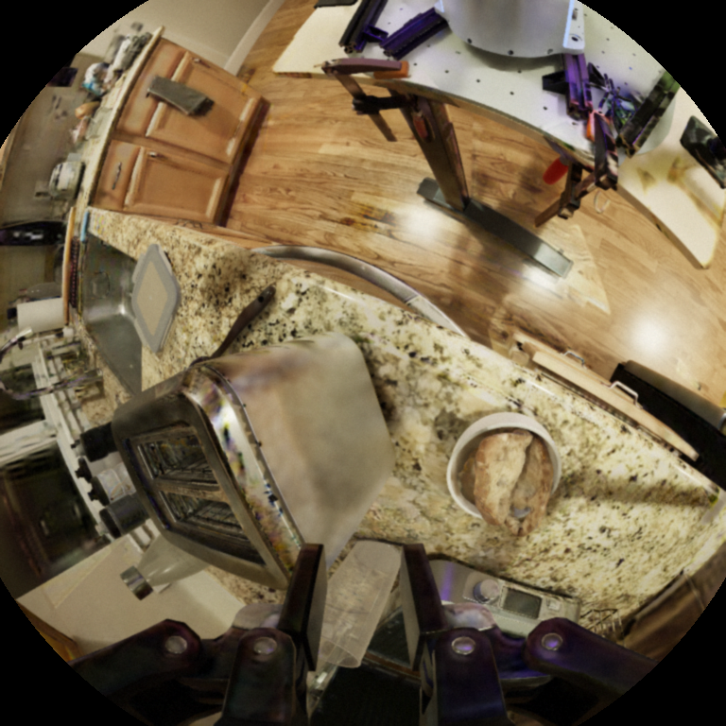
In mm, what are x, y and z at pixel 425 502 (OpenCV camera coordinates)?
(77, 172, 324)

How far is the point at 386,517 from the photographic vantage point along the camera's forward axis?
35.2 centimetres

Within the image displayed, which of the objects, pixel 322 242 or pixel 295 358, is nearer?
pixel 295 358

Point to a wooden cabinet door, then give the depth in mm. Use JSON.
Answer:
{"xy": [187, 131], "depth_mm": 917}

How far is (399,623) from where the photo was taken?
27.9 centimetres

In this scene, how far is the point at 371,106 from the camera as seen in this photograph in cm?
31.6

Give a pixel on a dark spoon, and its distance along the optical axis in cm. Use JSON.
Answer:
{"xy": [252, 310], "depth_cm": 34.6}

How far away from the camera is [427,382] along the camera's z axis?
295 mm

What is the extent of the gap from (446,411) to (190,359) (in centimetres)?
42.4

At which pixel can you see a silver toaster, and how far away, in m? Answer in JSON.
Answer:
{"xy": [250, 461], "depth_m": 0.148}

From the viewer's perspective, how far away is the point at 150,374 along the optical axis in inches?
20.86

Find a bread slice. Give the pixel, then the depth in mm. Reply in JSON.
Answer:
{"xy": [478, 475], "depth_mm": 191}

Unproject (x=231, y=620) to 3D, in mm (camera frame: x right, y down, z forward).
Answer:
(-273, 532, 388)

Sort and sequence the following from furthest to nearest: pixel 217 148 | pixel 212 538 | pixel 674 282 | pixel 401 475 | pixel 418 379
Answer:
pixel 217 148 > pixel 674 282 > pixel 401 475 > pixel 418 379 > pixel 212 538

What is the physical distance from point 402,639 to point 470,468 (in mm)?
310

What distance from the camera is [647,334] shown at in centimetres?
79.2

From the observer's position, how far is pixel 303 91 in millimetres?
1125

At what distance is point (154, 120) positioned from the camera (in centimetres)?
72.8

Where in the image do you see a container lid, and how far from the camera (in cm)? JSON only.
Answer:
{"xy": [145, 274], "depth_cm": 46.0}

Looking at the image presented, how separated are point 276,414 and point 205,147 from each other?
1.639 metres

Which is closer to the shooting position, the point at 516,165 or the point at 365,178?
the point at 516,165

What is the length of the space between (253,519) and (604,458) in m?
0.339
